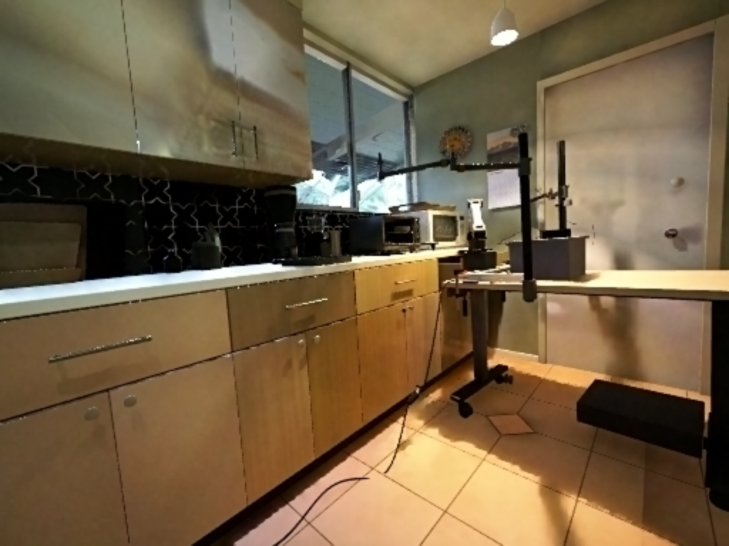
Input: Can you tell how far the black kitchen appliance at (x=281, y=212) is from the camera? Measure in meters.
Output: roughly 1.66 m
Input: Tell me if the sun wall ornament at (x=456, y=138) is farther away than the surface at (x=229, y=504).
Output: yep
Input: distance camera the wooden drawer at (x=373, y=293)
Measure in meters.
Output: roughly 1.57 m
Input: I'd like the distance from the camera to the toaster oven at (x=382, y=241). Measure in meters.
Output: roughly 1.96 m
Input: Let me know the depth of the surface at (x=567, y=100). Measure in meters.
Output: roughly 2.18 m
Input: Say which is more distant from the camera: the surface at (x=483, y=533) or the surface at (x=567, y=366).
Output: the surface at (x=567, y=366)
